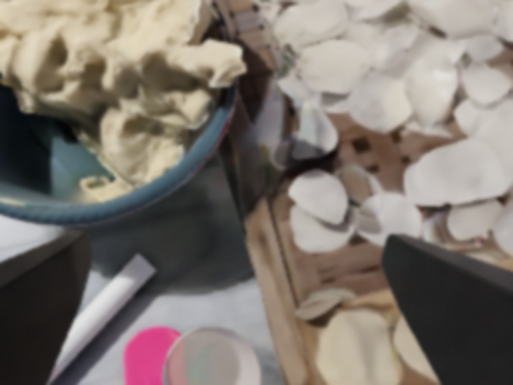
Do you know how wide the off-white disc at (454, 173) is in centimeters? Number only.
Answer:
4.7
Give the true size of the off-white disc at (454, 173) along its longest axis. Give it in centimeters. Number only.
Answer:
7.2
